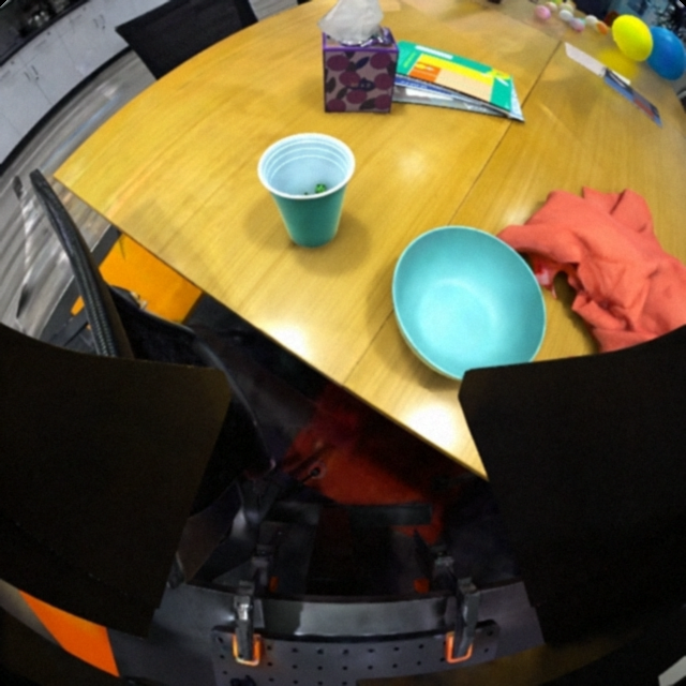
Camera distance of the teal cup at (286, 162), in cm? No need to be exact.
33 centimeters
Tell me the distance from the viewpoint to the green yellow booklet at (436, 71). Give it in cm. No need to be exact.
50 centimeters
Range to the purple tissue box at (364, 62), in cm? No need to be exact.
37 centimeters
Find the depth of the blue grey booklet at (416, 85). Give it in cm. No need to be exact.
49 centimeters
What's the distance from my viewpoint to the teal bowl at (476, 311), in cm? No need to be exact.
38 centimeters
What's the distance to the point at (317, 243) from the camera position, in cm? No need to be exact.
38 centimeters
Which of the point at (208, 631) and the point at (161, 23) is at the greater distance from the camera?
the point at (161, 23)
